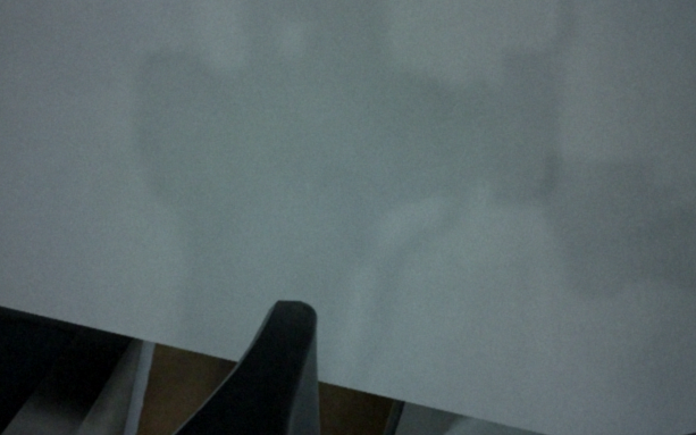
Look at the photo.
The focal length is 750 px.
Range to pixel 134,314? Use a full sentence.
The distance between the lens and pixel 134,314 is 12.5 inches.
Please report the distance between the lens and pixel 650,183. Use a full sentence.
Measured from the camera, pixel 650,183 is 11.9 inches away.
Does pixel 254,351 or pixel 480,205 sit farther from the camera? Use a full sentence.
Out of pixel 254,351 and pixel 480,205, the one further from the camera is pixel 480,205.
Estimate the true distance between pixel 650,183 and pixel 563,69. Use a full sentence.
The distance separating pixel 650,183 and pixel 563,69 is roughly 2.3 inches.
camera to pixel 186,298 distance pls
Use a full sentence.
Judging by eye, pixel 186,298 is 12.5 inches from the camera.
